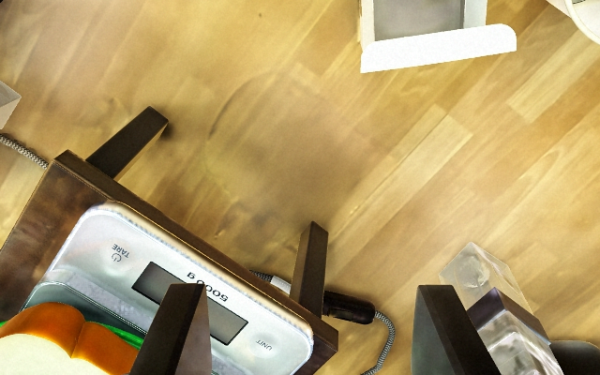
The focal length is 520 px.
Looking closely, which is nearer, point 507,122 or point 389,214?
point 507,122

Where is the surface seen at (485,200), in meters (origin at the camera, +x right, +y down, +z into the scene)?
(0.152, 0.010, 0.426)

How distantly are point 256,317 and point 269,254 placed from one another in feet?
0.57

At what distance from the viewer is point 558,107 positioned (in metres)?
0.39

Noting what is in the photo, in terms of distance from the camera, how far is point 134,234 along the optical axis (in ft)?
0.89

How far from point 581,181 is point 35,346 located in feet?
1.30

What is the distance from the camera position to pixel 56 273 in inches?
11.13

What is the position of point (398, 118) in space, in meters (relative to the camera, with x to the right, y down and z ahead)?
(0.077, -0.053, 0.402)

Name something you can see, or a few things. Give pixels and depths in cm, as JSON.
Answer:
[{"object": "inline cable switch", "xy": [366, 314], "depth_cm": 46.4}]

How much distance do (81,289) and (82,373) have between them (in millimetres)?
46

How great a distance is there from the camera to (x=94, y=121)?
42.1cm

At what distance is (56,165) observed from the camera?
278mm

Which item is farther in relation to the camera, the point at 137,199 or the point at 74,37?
the point at 74,37

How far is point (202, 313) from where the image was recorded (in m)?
0.10

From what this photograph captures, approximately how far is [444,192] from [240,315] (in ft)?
0.70

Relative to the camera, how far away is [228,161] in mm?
428

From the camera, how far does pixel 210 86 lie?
40.2 centimetres

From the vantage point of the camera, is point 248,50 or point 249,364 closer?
point 249,364
